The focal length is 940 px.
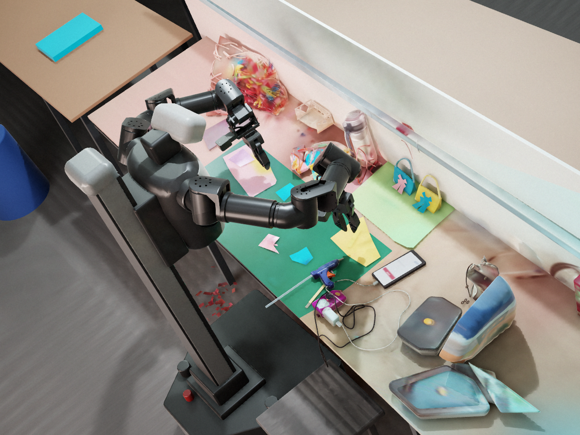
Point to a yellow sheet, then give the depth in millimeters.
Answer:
[361, 245], 3258 millimeters

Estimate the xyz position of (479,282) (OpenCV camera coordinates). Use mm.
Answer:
(583, 202, 2885)

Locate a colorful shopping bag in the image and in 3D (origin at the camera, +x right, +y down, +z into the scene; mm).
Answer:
(467,334), at (496, 328, 2617)

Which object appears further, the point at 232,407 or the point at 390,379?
the point at 232,407

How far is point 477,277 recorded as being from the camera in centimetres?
288.0

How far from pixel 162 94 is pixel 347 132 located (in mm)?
682

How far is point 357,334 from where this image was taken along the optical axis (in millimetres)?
3010

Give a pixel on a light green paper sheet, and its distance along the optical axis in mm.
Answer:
(377, 190), 3416 mm

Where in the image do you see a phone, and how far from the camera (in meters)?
[413, 263], 3.125 meters

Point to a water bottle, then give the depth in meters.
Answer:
(362, 142), 3.429 meters

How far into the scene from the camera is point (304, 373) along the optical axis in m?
3.530

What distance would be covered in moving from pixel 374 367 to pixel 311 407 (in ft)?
1.383

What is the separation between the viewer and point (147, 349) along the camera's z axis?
4222 mm

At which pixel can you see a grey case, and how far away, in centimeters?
[434,311], 291.1 centimeters

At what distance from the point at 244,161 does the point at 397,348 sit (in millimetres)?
1152

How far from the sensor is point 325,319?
121.59 inches

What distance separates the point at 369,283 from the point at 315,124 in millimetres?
874

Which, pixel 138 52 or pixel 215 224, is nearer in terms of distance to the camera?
pixel 215 224

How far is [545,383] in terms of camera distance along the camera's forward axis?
2.698 metres

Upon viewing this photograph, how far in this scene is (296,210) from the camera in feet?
8.883

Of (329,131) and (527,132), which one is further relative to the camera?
(329,131)

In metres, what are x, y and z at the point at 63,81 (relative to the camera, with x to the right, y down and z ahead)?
(-1.098, -0.658, 4.538)

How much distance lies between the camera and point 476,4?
400.1 centimetres
